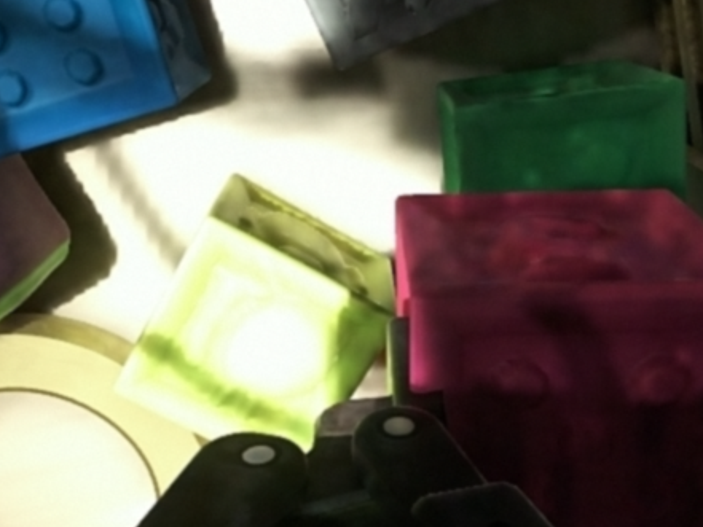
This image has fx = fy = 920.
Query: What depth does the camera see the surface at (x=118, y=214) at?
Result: 274mm.
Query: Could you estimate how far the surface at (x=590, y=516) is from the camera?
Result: 146mm.
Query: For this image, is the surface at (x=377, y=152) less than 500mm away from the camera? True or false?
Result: True.
